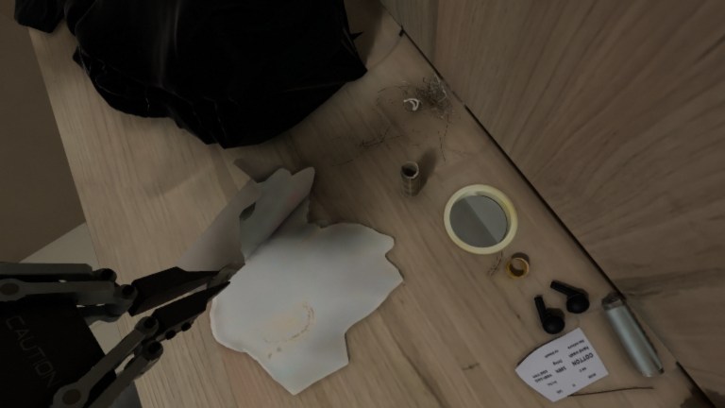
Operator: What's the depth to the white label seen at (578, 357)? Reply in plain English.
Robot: From the viewpoint of this photo, the white label seen at (578, 357) is 301 millimetres away.
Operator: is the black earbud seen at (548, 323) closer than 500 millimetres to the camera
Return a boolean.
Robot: True
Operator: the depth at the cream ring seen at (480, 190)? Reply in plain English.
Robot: The image puts the cream ring seen at (480, 190) at a depth of 355 millimetres.
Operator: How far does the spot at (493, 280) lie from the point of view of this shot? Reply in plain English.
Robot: The camera sees the spot at (493, 280) at a depth of 330 millimetres.
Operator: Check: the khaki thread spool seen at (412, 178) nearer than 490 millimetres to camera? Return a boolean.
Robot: True
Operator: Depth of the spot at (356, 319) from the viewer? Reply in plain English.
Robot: From the look of it, the spot at (356, 319) is 335 millimetres from the camera.
